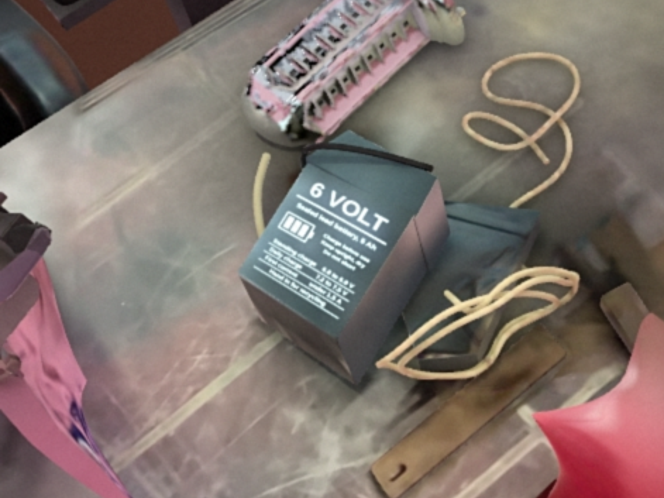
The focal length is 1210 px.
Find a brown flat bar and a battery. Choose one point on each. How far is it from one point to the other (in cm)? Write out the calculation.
Brown flat bar: at (471, 404), depth ≈ 65.6 cm
Battery: at (327, 264), depth ≈ 62.8 cm
Offset across the image ≈ 10.7 cm
Depth offset = 65.6 − 62.8 = 2.8 cm
Straight-line distance = √(offset across the image² + depth offset²) = √(10.7² + 2.8²) = 11.1 cm
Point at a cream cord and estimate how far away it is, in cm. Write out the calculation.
Location: (456, 375)
Edges: (409, 376), (542, 266)
Apparent span = √((542 − 409)² + (376 − 266)²) = 173 px
Actual span ≈ 9.3 cm
Distance from the camera = focal length × actual span / apparent span = 1210 × 9.3 / 173 = 65.0 cm
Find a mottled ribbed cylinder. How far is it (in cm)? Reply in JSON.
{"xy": [278, 106], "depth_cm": 71.2}
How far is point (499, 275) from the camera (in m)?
0.670
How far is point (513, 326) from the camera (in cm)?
66.6
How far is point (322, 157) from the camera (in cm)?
64.7
